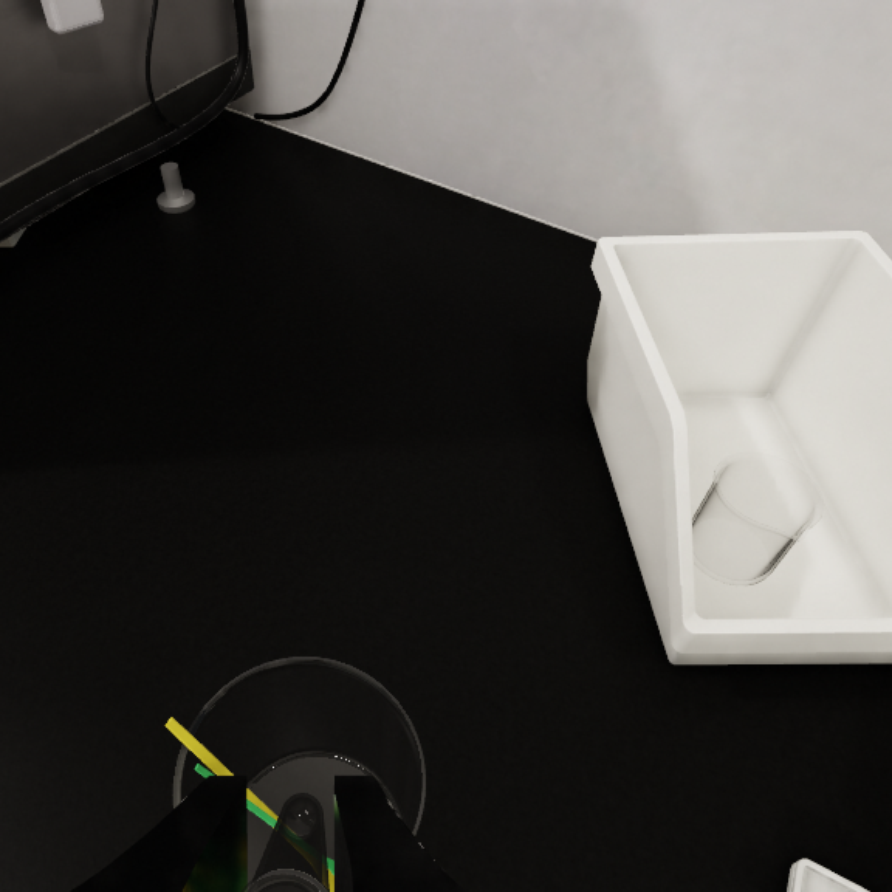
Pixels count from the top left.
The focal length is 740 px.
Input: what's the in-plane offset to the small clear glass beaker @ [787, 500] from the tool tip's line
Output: Right: 0.245m, up: 0.017m.
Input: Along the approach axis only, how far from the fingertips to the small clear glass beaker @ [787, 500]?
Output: 0.276m.
